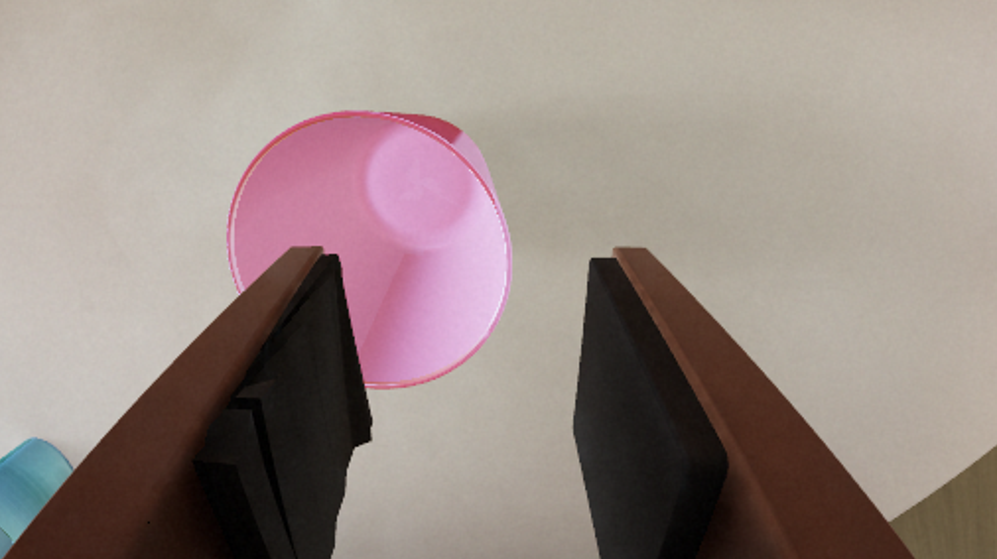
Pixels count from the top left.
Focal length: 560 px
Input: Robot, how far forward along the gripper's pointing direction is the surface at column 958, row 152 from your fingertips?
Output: I'd say 132mm.
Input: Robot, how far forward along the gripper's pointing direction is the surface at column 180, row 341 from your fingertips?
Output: I'd say 162mm.
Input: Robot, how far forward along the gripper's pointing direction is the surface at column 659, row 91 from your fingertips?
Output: I'd say 144mm.
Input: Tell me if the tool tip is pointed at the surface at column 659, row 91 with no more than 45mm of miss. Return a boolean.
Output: false
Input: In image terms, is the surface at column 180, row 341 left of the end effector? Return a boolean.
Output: true
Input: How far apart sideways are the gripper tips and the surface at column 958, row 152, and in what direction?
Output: Just about 218mm right.
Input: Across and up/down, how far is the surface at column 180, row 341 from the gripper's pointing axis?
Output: The gripper should go 151mm left and 94mm down.
